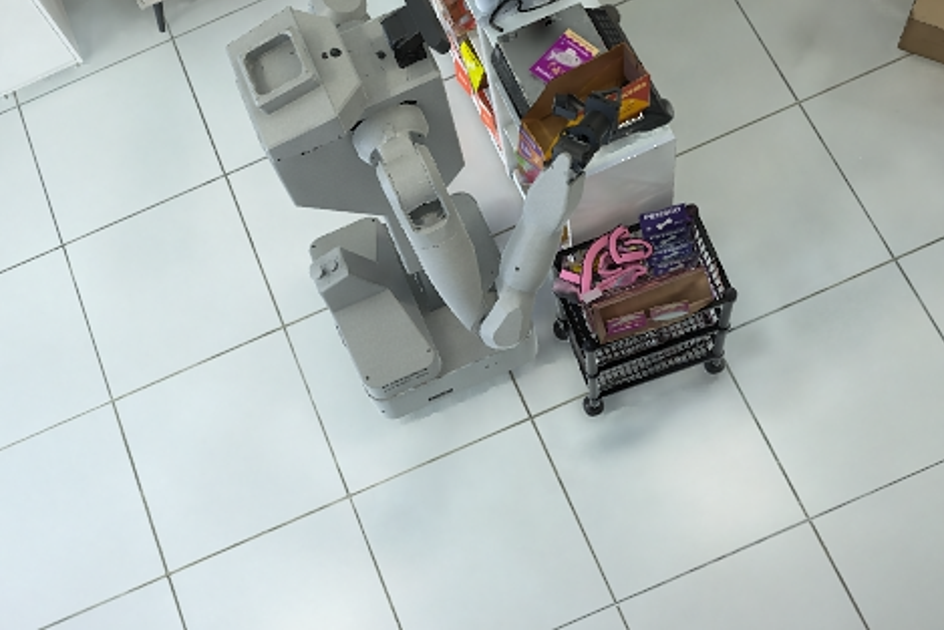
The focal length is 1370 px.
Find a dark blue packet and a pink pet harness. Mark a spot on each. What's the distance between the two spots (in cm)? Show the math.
Dark blue packet: pixel (651, 218), depth ≈ 346.4 cm
Pink pet harness: pixel (618, 270), depth ≈ 341.5 cm
Difference in the image plane ≈ 16.0 cm
Depth difference = 346.4 − 341.5 = 4.9 cm
Distance = √(difference in the image plane² + depth difference²) = √(16.0² + 4.9²) = 16.7 cm
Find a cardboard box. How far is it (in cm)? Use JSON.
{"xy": [691, 284], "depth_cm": 344.8}
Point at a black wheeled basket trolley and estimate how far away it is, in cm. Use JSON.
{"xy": [713, 329], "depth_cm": 358.8}
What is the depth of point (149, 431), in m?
4.113
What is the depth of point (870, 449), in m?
3.746
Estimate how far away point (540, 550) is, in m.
3.792
